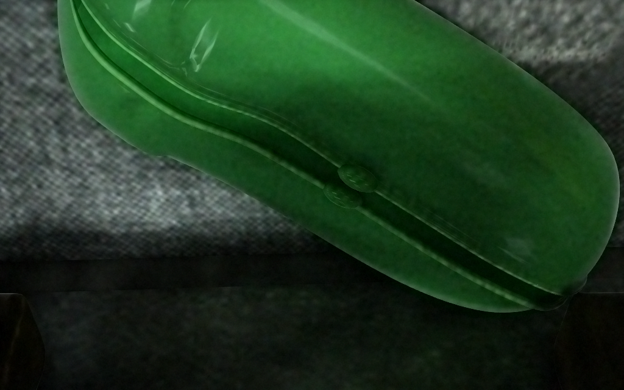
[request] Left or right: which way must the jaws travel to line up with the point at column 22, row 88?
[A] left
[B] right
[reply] A
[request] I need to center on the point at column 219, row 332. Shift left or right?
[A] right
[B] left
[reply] B
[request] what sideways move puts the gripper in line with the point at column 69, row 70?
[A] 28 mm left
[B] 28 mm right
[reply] A
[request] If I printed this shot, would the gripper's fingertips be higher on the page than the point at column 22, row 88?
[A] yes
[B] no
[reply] B
